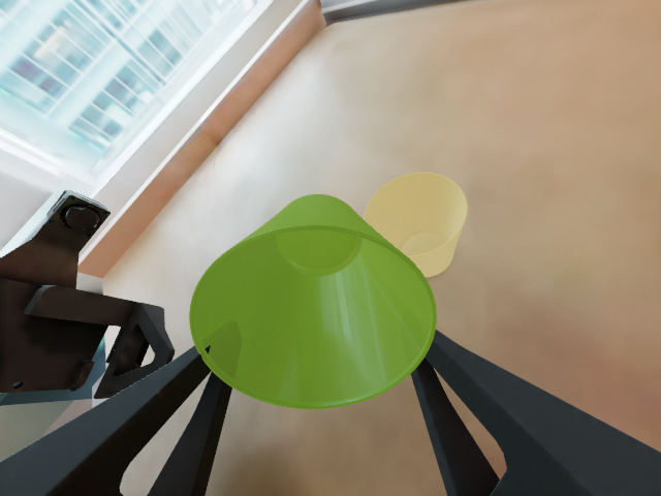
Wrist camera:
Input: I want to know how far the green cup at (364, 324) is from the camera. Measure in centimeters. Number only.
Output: 11.6
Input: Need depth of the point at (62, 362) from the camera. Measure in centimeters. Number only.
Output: 16.7
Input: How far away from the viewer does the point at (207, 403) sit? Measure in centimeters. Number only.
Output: 8.7
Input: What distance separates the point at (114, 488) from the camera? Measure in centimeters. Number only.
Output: 4.7
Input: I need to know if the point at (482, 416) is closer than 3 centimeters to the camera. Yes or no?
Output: No.
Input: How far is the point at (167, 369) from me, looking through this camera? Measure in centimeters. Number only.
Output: 6.9
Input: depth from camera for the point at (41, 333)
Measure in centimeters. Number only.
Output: 16.0
